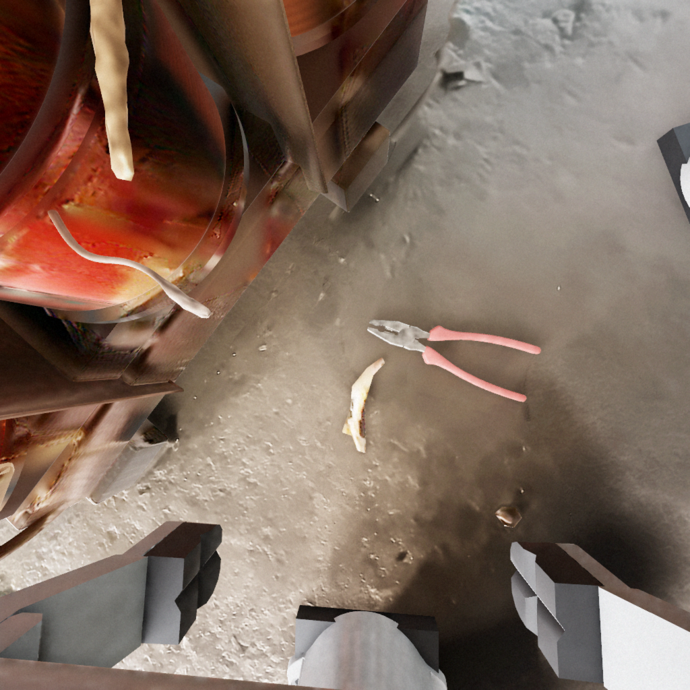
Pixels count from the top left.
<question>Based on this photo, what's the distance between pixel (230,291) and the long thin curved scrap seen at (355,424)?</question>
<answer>220mm</answer>
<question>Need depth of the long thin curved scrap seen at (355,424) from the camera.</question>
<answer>364mm</answer>
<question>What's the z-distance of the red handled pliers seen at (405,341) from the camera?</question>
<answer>361mm</answer>
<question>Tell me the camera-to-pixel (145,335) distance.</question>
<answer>265mm</answer>
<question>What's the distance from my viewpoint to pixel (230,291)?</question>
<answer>312mm</answer>
